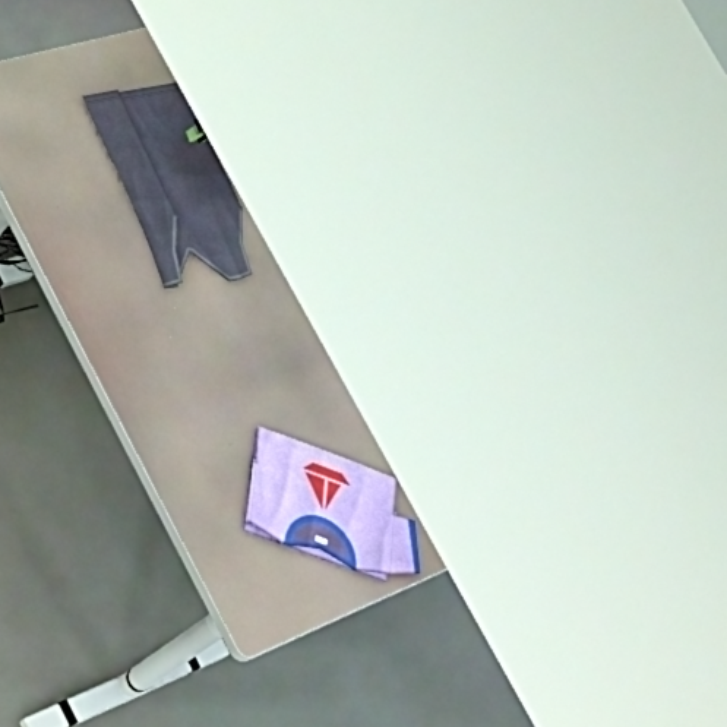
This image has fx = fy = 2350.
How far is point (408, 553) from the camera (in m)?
4.40
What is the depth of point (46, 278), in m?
4.25
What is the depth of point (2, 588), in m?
4.97
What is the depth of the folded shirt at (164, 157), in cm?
468.8
